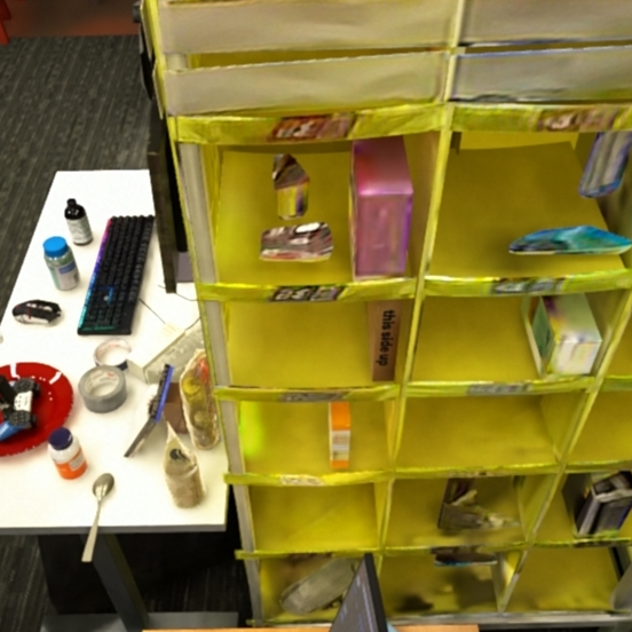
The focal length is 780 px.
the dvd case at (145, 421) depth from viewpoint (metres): 1.5
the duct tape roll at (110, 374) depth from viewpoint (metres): 1.8
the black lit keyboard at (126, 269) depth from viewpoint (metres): 2.0
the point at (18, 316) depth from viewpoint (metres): 1.9
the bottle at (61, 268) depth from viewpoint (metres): 1.9
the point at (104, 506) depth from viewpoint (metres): 1.6
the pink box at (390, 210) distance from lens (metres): 1.0
